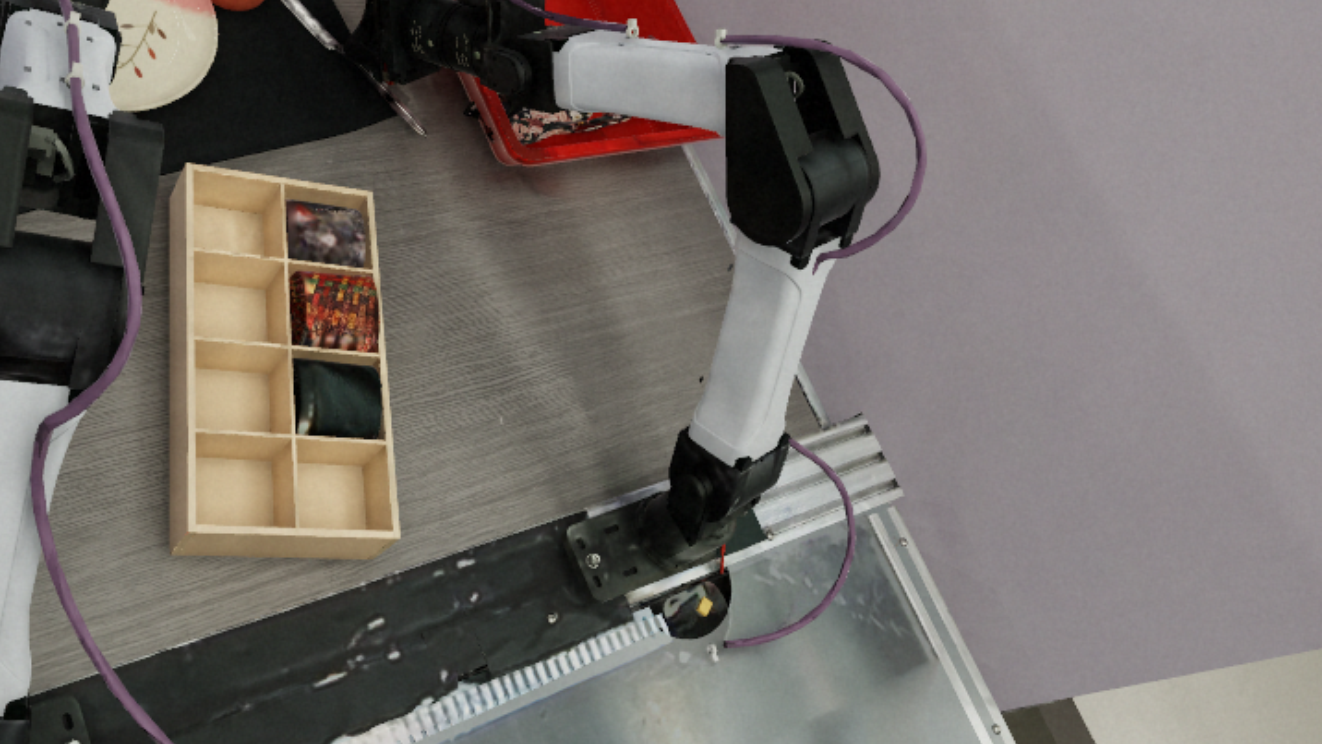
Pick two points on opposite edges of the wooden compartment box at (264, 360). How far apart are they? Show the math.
Physical size ≈ 16.8 cm
Edges: (170, 360), (385, 360)
Size in the image = 385 − 170 = 215 px
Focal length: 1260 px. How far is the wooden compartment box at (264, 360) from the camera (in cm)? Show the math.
Depth = focal length × physical size ÷ size in the image = 1260 × 16.8 ÷ 215 = 98.5 cm
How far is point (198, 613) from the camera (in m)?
0.918
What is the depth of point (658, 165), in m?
1.333
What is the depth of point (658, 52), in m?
0.912
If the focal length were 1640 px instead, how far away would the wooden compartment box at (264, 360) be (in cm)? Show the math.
Depth = focal length × physical size ÷ size in the image = 1640 × 16.8 ÷ 215 = 128.1 cm
